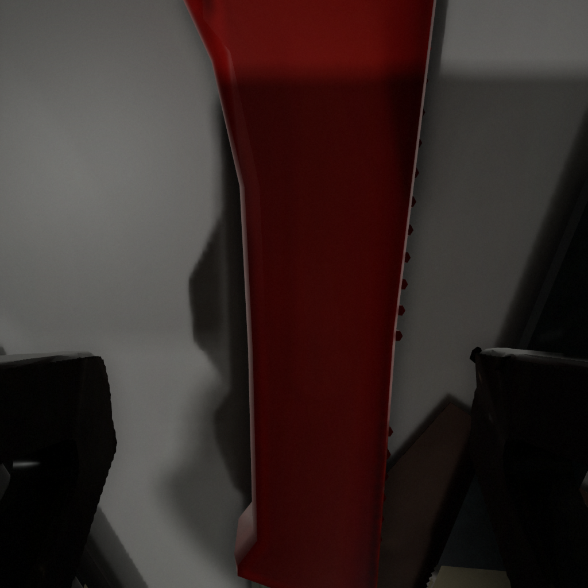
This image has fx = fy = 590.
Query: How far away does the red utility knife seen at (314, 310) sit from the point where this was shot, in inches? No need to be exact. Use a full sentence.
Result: From where the picture was taken, the red utility knife seen at (314, 310) is about 3in away.
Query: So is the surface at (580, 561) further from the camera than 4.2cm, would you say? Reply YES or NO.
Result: YES.
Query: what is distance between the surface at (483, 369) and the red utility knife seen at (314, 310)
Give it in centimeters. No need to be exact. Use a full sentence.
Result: The distance of the surface at (483, 369) from the red utility knife seen at (314, 310) is about 3cm.
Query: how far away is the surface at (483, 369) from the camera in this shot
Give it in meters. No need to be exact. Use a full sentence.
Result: From the lens, the surface at (483, 369) is about 0.07m away.
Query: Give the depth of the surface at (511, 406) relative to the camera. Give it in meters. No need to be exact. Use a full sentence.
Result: The range from the camera to the surface at (511, 406) is 0.06m.
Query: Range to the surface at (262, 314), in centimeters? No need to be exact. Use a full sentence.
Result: The z-distance from the camera to the surface at (262, 314) is 9cm.
